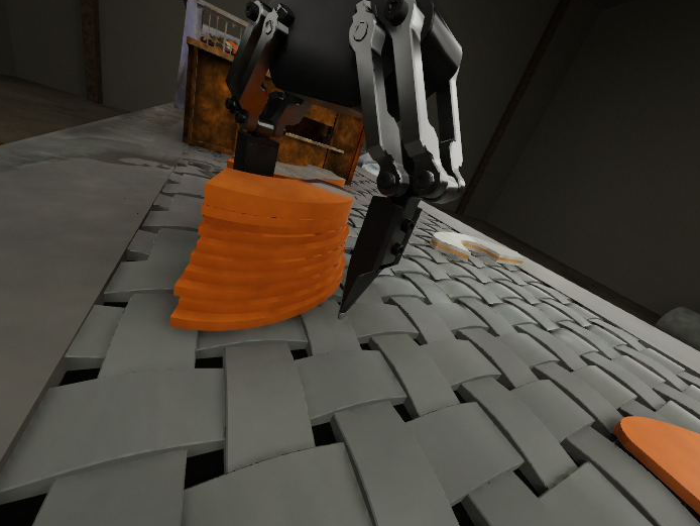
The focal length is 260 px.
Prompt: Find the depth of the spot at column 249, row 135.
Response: 14.0cm

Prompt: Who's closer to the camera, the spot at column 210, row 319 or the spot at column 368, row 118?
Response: the spot at column 368, row 118

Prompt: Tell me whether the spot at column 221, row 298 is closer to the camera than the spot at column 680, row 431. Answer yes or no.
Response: yes

